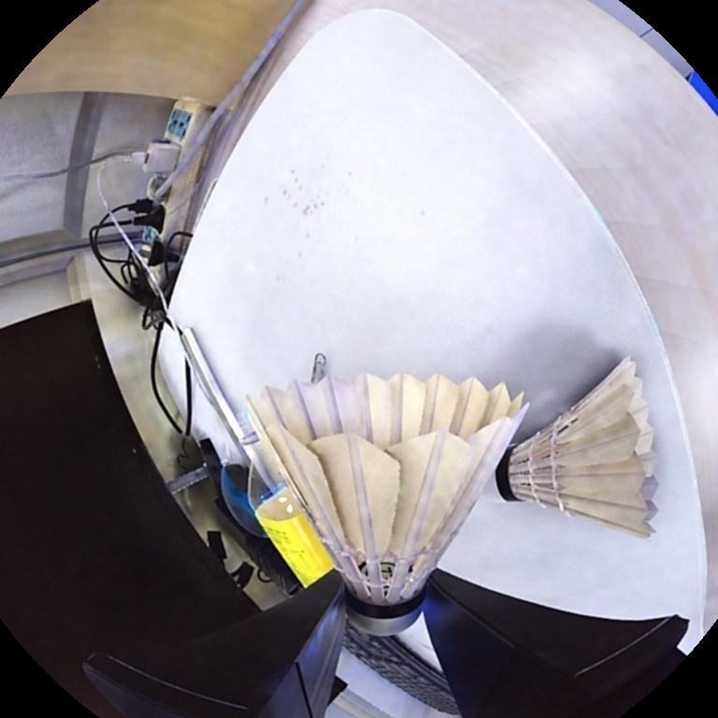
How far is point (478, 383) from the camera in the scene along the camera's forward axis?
83 millimetres

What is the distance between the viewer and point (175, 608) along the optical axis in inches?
6.78

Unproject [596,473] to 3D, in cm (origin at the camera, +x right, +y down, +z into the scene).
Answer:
(7.2, 3.5, 6.8)

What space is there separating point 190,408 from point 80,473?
15.2cm

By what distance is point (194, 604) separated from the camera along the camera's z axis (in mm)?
186

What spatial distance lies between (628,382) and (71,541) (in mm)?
384

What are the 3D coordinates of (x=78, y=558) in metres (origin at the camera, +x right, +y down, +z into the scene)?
(-0.237, 0.169, 0.138)

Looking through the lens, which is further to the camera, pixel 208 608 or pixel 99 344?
pixel 99 344

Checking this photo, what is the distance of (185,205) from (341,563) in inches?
15.85

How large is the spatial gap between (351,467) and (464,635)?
0.167 feet

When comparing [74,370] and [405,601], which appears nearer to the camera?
[405,601]

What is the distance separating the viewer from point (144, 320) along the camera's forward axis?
361 mm

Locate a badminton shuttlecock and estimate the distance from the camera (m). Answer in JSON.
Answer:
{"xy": [427, 478], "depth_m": 0.043}

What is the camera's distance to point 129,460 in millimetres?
216

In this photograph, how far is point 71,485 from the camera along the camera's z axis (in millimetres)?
165

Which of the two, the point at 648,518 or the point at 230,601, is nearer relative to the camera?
the point at 648,518

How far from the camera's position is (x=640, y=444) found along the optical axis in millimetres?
86

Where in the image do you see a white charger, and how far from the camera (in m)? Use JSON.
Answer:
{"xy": [156, 160], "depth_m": 0.240}

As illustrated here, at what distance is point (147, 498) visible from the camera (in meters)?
0.211
